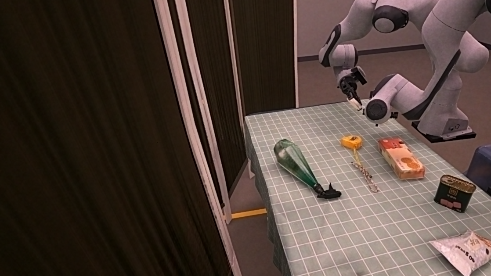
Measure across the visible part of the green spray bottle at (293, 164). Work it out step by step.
Actual size ≈ 7.9 cm
Edge pixels: (287, 170), (304, 157)
Apparent size = √((304 - 287)² + (170 - 157)²) = 21 px
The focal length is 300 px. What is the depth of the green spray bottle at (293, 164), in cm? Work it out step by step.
Depth = focal length × actual size / apparent size = 300 × 7.9 / 21 = 112.9 cm
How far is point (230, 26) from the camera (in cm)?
174.7
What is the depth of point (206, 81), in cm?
155.6
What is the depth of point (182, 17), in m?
1.295
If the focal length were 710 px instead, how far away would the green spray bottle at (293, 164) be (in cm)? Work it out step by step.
Depth = focal length × actual size / apparent size = 710 × 7.9 / 21 = 267.1 cm
